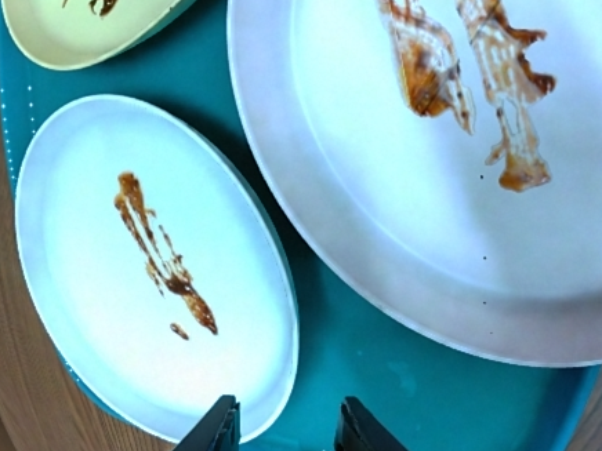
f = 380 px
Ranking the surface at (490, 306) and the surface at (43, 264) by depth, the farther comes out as the surface at (43, 264).
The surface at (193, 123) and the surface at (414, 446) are 17.4 centimetres apart.
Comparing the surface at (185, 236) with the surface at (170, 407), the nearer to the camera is the surface at (185, 236).
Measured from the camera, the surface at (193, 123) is 14.6 centimetres away.
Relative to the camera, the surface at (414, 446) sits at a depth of 15.2 centimetres.
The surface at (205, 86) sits 13.9 centimetres from the camera.
